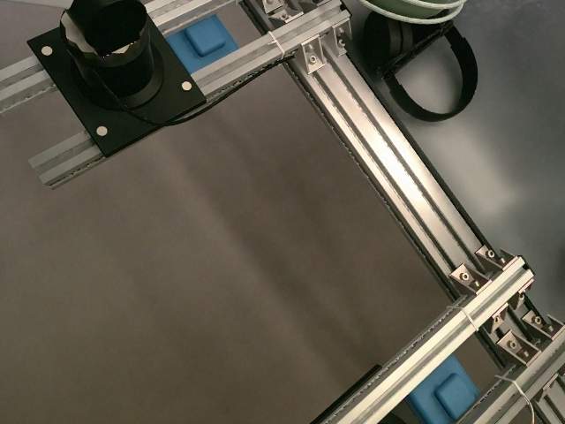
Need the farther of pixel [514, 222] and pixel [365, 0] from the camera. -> pixel [514, 222]
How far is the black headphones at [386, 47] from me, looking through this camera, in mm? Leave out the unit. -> 481
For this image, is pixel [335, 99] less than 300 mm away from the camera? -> no
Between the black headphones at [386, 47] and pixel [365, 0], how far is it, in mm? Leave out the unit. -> 60
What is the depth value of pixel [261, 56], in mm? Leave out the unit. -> 476
